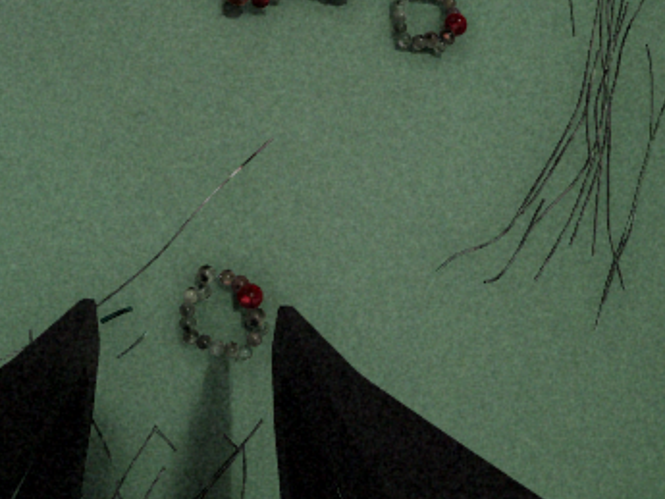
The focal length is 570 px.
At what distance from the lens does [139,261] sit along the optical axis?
0.519 feet

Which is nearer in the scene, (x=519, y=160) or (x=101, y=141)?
(x=101, y=141)

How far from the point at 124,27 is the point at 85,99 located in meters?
0.027

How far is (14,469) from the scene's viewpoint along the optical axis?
5.9 cm

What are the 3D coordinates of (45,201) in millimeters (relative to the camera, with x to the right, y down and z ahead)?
(-85, -14, 153)

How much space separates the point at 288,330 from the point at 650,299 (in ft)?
0.530

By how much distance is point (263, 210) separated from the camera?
0.167 m

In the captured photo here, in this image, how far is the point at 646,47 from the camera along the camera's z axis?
0.203 m

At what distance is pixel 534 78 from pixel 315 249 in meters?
0.102

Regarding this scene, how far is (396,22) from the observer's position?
0.176 m

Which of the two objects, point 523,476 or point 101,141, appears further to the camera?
point 523,476

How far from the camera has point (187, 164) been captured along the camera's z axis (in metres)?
0.163

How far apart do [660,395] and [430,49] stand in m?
0.158

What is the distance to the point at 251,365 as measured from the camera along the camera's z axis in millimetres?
164

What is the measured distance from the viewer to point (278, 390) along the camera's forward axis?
0.365 feet

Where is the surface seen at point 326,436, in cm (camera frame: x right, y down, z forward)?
(0.0, 2.6, 7.8)

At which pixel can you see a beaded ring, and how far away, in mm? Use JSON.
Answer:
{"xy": [241, 286], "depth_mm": 158}
